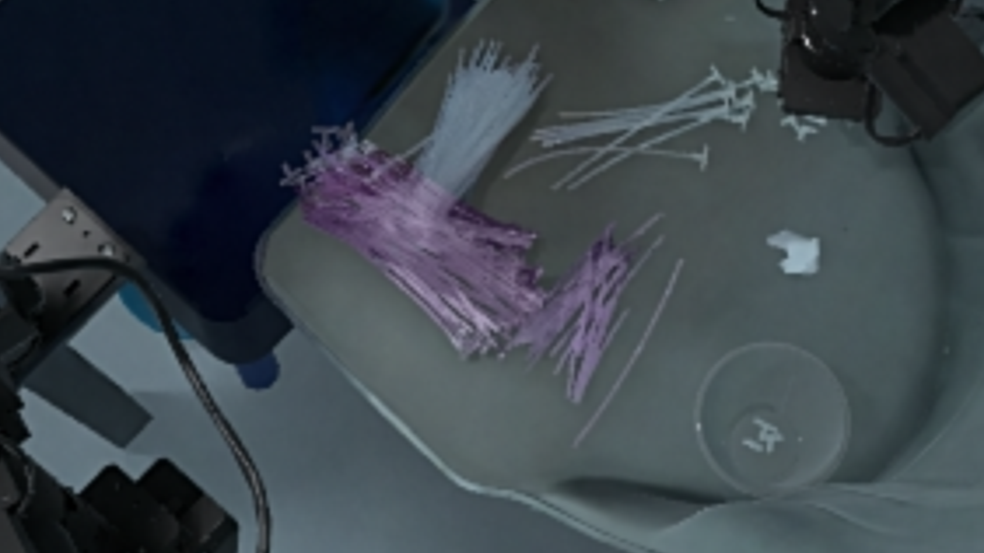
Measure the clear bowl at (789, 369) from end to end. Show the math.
Physical size ≈ 11.1 cm
Endpoints: (748, 346), (796, 492)
Size in the image = sqrt((796 - 748)^2 + (492 - 346)^2) = 154 px
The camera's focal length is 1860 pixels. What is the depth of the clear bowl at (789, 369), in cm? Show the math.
Distance from the camera = focal length * physical size / size in the image = 1860 * 11.1 / 154 = 134.1 cm
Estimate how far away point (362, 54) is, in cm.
149.2
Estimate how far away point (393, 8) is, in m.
1.503
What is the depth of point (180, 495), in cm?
94.7
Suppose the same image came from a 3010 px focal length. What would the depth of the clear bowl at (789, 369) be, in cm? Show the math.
Distance from the camera = focal length * physical size / size in the image = 3010 * 11.1 / 154 = 217.0 cm
